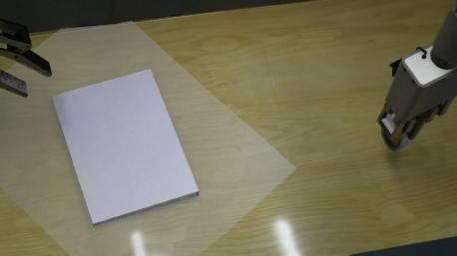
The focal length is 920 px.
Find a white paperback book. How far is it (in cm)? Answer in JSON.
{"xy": [135, 169], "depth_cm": 123.2}
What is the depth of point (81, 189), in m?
1.221
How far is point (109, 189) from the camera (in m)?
1.214
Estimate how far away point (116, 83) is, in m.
1.303
